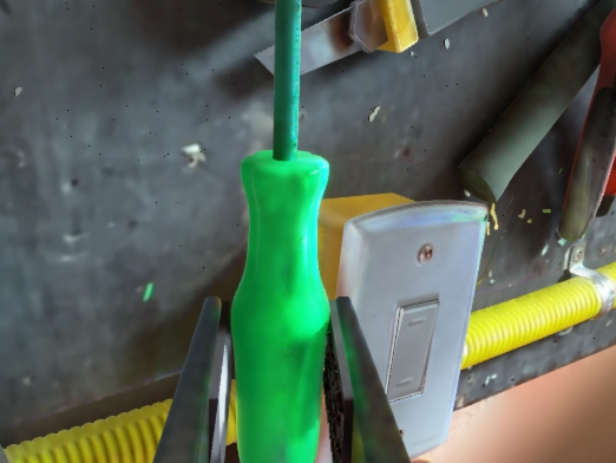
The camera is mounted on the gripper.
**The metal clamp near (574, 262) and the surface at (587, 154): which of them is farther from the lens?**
The metal clamp near (574, 262).

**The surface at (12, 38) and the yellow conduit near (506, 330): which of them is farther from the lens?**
The yellow conduit near (506, 330).

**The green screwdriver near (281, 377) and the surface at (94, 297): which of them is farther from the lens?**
The surface at (94, 297).

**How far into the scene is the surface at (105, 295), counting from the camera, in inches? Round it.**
11 inches.

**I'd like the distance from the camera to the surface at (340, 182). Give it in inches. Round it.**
13 inches.

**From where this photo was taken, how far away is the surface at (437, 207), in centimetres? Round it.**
31 centimetres.

